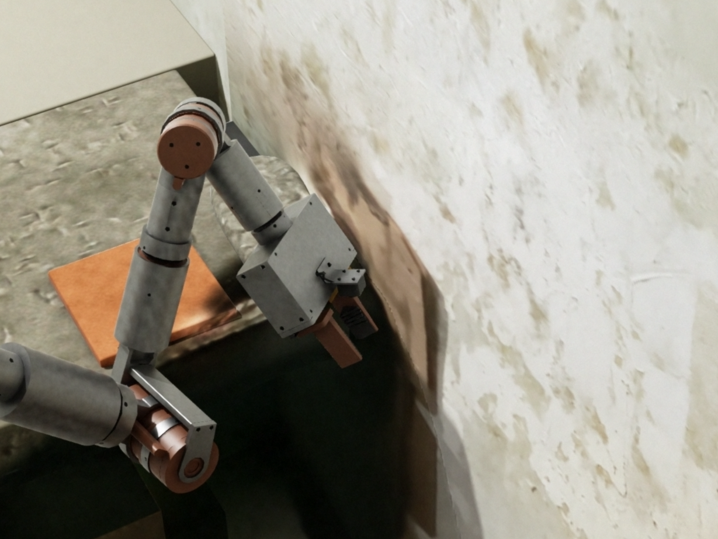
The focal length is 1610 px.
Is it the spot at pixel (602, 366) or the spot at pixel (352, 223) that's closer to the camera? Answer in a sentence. Depth-wise, of the spot at pixel (602, 366) and the spot at pixel (352, 223), the nearer is the spot at pixel (602, 366).
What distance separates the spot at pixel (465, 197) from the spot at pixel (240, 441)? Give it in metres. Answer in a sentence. As the crow flies, the spot at pixel (465, 197) to the spot at pixel (240, 441) is 1.15 m.
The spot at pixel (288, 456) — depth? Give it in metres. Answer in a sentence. The camera sees the spot at pixel (288, 456) at a depth of 2.93 m.
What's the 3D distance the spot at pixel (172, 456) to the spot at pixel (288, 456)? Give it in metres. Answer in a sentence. A string stretched from the spot at pixel (172, 456) to the spot at pixel (288, 456) would measure 1.34 m.
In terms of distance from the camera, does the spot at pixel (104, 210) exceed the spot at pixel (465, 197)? Yes.
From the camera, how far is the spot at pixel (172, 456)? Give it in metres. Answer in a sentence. The distance from the camera to the spot at pixel (172, 456) is 1.60 m.
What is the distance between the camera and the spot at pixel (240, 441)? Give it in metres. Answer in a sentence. The camera sees the spot at pixel (240, 441) at a depth of 2.92 m.
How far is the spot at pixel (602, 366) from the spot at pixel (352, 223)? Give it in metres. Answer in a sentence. The vector from the spot at pixel (602, 366) to the spot at pixel (352, 223) has a length of 0.61 m.
